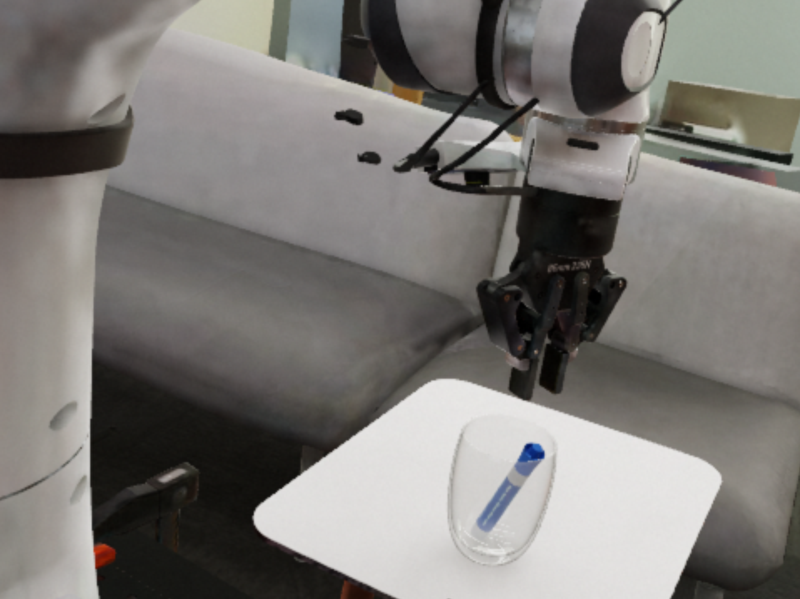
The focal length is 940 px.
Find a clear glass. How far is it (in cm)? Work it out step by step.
Pixel: (511, 506)
Endpoints: (484, 565), (514, 415)
Size in pixels = sqrt((514 - 484)**2 + (565 - 415)**2) = 153 px
Real size ~ 13.0 cm
Depth = focal length * real size / size in pixels = 940 * 13.0 / 153 = 79.9 cm
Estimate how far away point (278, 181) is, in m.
2.130
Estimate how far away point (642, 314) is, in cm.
187.5
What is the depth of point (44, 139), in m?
0.232
